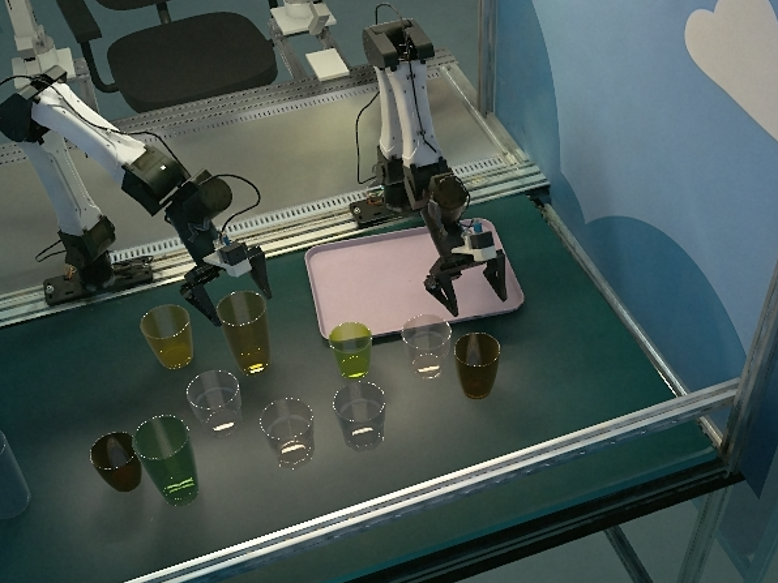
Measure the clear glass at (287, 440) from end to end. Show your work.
True size: about 11.2 cm
Endpoints: (287, 398), (287, 468)
Size in the image = 468 - 398 = 70 px
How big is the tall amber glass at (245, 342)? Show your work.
True size: about 15.1 cm
Endpoints: (239, 290), (249, 375)
Size in the image = sqrt((249 - 239)^2 + (375 - 290)^2) = 86 px
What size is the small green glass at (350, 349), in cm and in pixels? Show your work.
True size: about 9.8 cm
Endpoints: (350, 322), (350, 379)
Size in the image = 379 - 322 = 57 px
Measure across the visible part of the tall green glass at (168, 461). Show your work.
True size: about 7.5 cm
Endpoints: (143, 467), (194, 455)
Size in the image = sqrt((194 - 143)^2 + (467 - 455)^2) = 52 px
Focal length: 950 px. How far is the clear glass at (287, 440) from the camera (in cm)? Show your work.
Distance = focal length * true size / size in the image = 950 * 11.2 / 70 = 152.0 cm
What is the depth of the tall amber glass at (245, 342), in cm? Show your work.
Distance = focal length * true size / size in the image = 950 * 15.1 / 86 = 166.8 cm
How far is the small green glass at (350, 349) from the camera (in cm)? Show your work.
Distance = focal length * true size / size in the image = 950 * 9.8 / 57 = 163.3 cm
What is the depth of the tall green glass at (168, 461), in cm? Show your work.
Distance = focal length * true size / size in the image = 950 * 7.5 / 52 = 137.0 cm
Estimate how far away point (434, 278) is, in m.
1.638
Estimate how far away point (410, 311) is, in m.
1.756
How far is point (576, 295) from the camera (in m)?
1.774
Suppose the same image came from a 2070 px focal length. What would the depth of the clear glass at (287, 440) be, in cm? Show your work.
Distance = focal length * true size / size in the image = 2070 * 11.2 / 70 = 331.2 cm
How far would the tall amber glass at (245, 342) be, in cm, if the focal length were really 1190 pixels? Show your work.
Distance = focal length * true size / size in the image = 1190 * 15.1 / 86 = 208.9 cm
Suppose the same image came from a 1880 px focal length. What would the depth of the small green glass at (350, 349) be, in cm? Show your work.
Distance = focal length * true size / size in the image = 1880 * 9.8 / 57 = 323.2 cm
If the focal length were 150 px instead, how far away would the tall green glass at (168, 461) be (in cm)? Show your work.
Distance = focal length * true size / size in the image = 150 * 7.5 / 52 = 21.6 cm
